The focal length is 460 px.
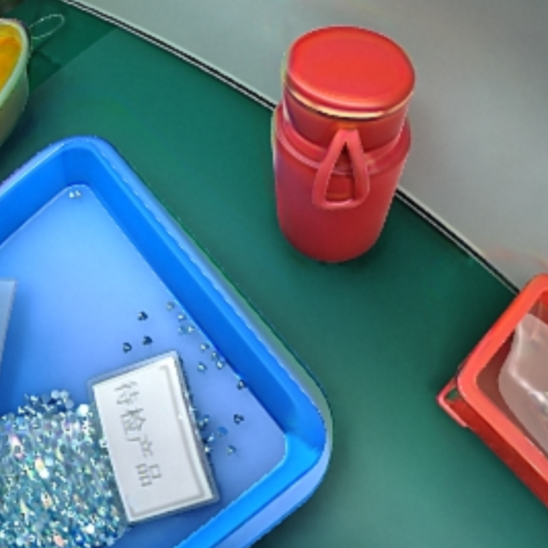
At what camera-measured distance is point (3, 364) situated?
285 millimetres

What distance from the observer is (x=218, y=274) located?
0.872ft

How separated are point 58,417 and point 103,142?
19.1cm

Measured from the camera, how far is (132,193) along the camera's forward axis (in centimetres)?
29.4

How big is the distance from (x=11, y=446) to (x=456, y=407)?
0.29 m

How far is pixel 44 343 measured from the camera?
0.29 metres

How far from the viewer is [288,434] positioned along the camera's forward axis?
25.7 centimetres

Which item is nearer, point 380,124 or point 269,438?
point 380,124

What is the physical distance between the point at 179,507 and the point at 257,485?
1.88 inches

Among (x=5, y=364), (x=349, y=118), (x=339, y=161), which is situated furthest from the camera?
(x=5, y=364)

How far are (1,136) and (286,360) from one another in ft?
1.02

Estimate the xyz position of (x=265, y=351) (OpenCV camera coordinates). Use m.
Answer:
(-0.004, 0.042, 0.248)

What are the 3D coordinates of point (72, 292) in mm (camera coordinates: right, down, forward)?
(-139, 8, 302)

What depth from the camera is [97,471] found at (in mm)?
250

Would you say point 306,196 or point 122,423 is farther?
point 122,423

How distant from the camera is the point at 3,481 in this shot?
249 mm

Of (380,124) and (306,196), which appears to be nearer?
(380,124)

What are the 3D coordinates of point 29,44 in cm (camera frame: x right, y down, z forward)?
(-20.6, -20.6, 33.2)

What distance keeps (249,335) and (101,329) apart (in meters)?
0.11

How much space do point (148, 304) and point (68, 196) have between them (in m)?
0.12

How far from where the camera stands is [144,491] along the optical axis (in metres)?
0.24

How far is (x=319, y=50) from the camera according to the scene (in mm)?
188

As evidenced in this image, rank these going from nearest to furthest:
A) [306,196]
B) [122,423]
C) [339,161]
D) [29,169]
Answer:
[339,161], [306,196], [122,423], [29,169]
